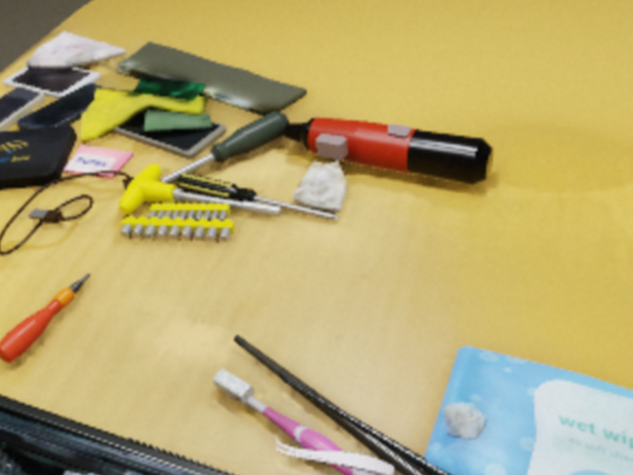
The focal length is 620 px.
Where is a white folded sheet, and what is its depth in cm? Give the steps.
Location: (71, 49)
Opposite edges: (35, 51), (113, 45)
Size in the image = sqrt((113 - 35)^2 + (51 - 45)^2) = 78 px
True size ≈ 12.4 cm
Depth = focal length * true size / size in the image = 620 * 12.4 / 78 = 98.6 cm
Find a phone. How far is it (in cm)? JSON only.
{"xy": [182, 141], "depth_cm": 72.1}
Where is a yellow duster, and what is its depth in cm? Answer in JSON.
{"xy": [106, 99], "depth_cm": 81.4}
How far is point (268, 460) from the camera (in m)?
0.41
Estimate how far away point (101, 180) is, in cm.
70.1
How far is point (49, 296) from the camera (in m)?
0.57
